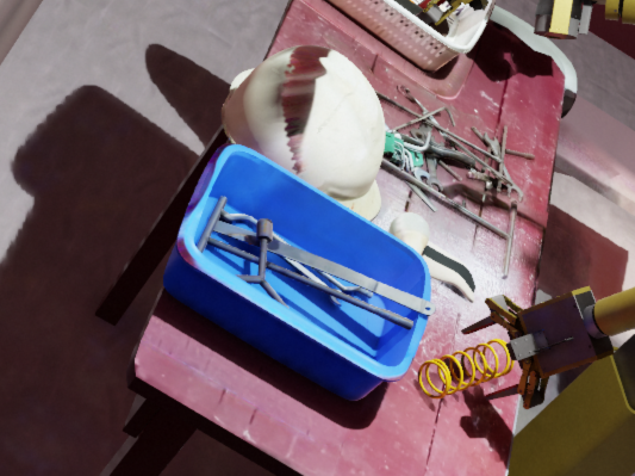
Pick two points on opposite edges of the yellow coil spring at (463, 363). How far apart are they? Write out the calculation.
True size ≈ 5.0 cm
Edges: (459, 351), (471, 386)
Size in pixels = √((471 - 459)² + (386 - 351)²) = 37 px
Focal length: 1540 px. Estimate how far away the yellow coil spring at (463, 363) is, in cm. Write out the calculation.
Distance from the camera = focal length · true size / size in pixels = 1540 · 5.0 / 37 = 208.1 cm
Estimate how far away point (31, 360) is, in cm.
308.5
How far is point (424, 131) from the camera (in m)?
2.431
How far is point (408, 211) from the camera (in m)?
2.279
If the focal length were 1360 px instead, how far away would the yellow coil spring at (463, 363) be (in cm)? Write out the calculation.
Distance from the camera = focal length · true size / size in pixels = 1360 · 5.0 / 37 = 183.8 cm
